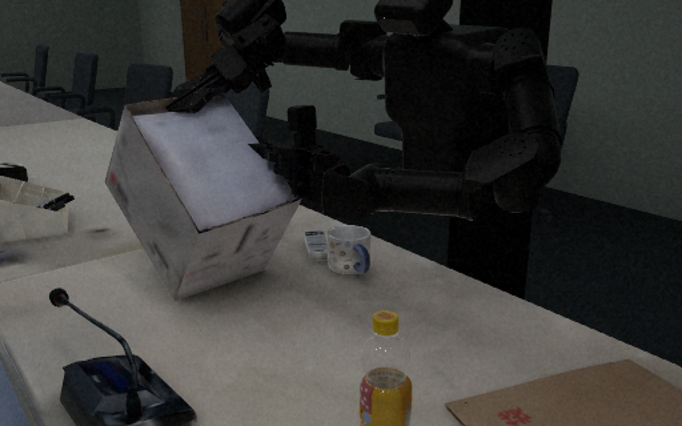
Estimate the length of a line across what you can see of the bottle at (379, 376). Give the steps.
True size ≈ 4.8 cm
Edge pixels: (364, 376), (407, 376)
Apparent size = 407 - 364 = 43 px
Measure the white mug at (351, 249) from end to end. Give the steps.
True size ≈ 9.1 cm
Edge pixels: (327, 249), (369, 249)
Apparent size = 369 - 327 = 42 px
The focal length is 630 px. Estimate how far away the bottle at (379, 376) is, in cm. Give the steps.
Depth = focal length · true size / apparent size = 630 · 4.8 / 43 = 70.3 cm
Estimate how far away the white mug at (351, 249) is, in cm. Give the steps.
Depth = focal length · true size / apparent size = 630 · 9.1 / 42 = 136.5 cm
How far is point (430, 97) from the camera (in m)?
1.363
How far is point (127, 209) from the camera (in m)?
1.304
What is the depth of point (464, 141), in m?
1.401
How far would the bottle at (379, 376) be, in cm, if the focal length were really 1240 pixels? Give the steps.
Depth = focal length · true size / apparent size = 1240 · 4.8 / 43 = 138.4 cm
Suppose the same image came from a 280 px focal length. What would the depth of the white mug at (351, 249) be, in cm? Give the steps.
Depth = focal length · true size / apparent size = 280 · 9.1 / 42 = 60.7 cm
